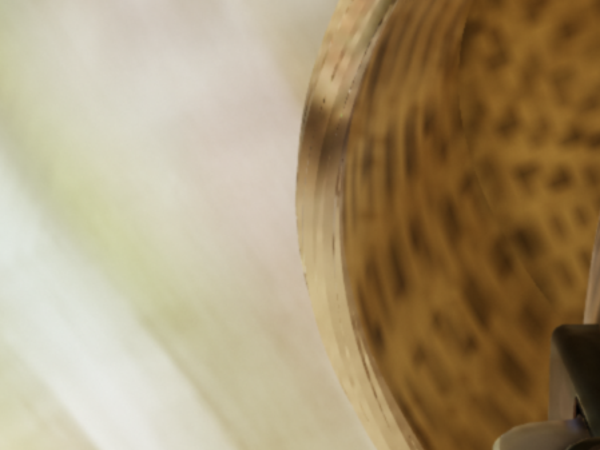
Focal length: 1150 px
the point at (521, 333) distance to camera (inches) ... 10.1
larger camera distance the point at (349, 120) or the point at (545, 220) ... point at (545, 220)
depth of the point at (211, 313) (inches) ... 10.3
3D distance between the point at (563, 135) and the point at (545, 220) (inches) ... 0.8
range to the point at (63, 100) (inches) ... 9.3
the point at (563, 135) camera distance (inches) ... 9.7
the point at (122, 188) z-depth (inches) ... 9.7
